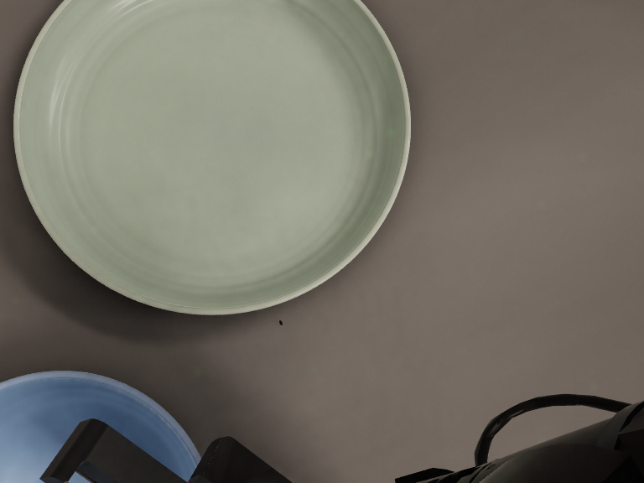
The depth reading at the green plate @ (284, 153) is 14.4 inches.
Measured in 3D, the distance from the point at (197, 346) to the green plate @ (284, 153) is 4.4 inches.
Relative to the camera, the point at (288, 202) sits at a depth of 14.3 inches.
